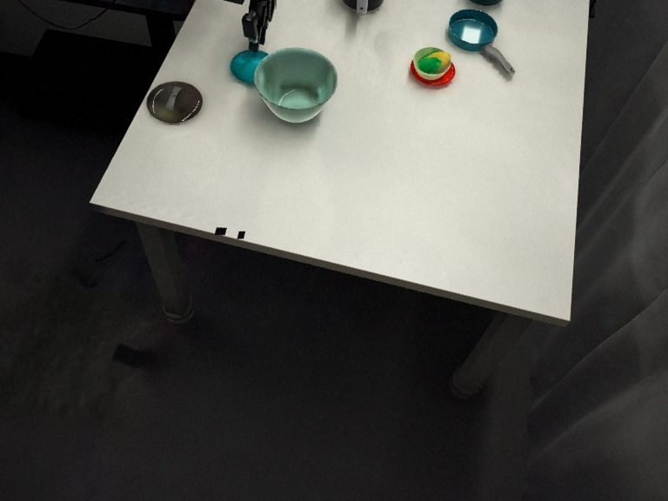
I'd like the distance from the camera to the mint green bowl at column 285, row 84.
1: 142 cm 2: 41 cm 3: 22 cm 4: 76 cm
1
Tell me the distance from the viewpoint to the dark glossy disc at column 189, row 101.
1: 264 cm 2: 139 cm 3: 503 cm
2
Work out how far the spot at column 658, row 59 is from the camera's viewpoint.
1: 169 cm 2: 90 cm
1
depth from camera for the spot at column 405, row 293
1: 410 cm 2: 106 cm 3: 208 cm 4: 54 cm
3
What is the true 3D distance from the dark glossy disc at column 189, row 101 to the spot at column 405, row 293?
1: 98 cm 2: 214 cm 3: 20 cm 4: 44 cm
1
